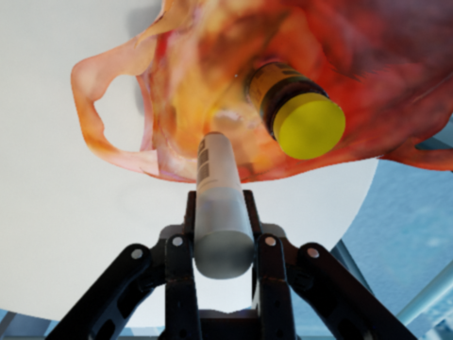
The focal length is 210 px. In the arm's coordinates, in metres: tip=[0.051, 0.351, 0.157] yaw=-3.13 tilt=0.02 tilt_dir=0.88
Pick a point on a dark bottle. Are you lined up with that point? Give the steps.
Dark bottle: at (276, 85)
Where the gripper would land: (217, 154)
Gap right in the picture ~ 0.040 m
Gap up in the picture ~ 0.064 m
Picture right, in the arm's axes = (cos(yaw), sin(yaw)) = (cos(-3.13), sin(-3.13)) = (-1.000, -0.012)
Picture up, in the arm's axes = (-sin(yaw), cos(yaw)) = (0.012, -1.000)
Move = gap right * picture right + gap up * picture up = 0.040 * (-1.000, -0.012) + 0.064 * (0.012, -1.000) = (-0.039, -0.064) m
Target = tip + move = (0.051, 0.351) + (-0.039, -0.064) = (0.012, 0.287) m
Length of the move = sqrt((-0.039)**2 + (-0.064)**2) = 0.075 m
Lined up (within 0.02 m)? 0.075 >= 0.02, so no
